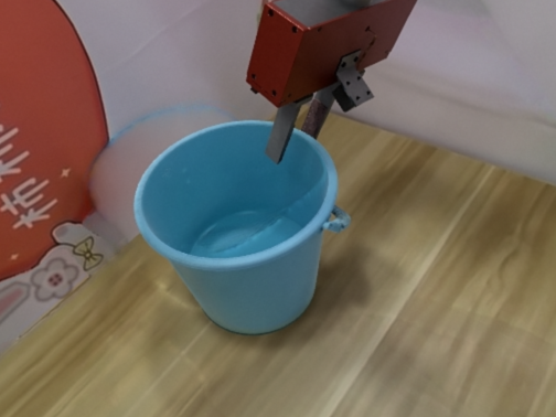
For this image, determine the depth of the surface at [311, 260]. -> 481 mm
Estimate the camera's range to the blue bucket at [205, 195]. -> 575 mm
What distance separates the surface at [226, 129] from the camera? -> 532 mm
How far apart, point to point, are the blue bucket at [205, 195] and the surface at [218, 196]? -> 20 mm
the surface at [263, 192] further from lens than the surface at [257, 83] -> yep
Taking 300 mm as the threshold, is the surface at [288, 258] beyond it from the camera? -> yep
Range to the surface at [268, 327]? -> 532 mm
does the camera sit more than 400 mm from the surface at [218, 196] -> yep
